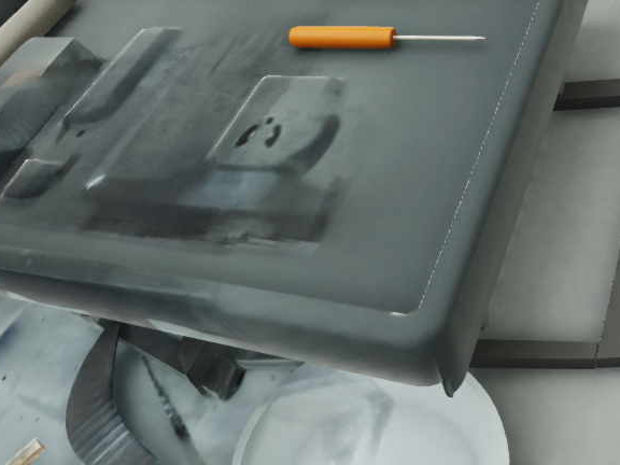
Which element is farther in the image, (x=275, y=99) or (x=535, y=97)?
(x=275, y=99)

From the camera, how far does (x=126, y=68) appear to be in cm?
49.3

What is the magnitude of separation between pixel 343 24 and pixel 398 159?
0.453 ft

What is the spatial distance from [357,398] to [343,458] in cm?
2.7

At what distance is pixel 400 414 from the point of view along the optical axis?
333 mm

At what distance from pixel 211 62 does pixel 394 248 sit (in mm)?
215

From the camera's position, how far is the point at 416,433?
324 mm

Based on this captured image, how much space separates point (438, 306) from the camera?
26.3cm

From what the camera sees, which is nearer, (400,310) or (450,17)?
(400,310)

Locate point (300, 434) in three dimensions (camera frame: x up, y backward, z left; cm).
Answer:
(-9.0, -33.4, 0.4)

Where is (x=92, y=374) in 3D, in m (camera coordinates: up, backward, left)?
(-0.073, -0.391, 0.113)

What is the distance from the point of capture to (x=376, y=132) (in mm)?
382

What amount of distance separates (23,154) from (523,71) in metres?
0.307

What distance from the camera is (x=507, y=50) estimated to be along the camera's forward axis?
1.297 feet

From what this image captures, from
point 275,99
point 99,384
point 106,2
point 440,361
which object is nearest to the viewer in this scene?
point 440,361

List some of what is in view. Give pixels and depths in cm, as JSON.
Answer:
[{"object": "orange handled screwdriver", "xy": [362, 34], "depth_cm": 42.7}]

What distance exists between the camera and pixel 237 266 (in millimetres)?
348

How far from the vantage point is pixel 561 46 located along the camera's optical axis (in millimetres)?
369
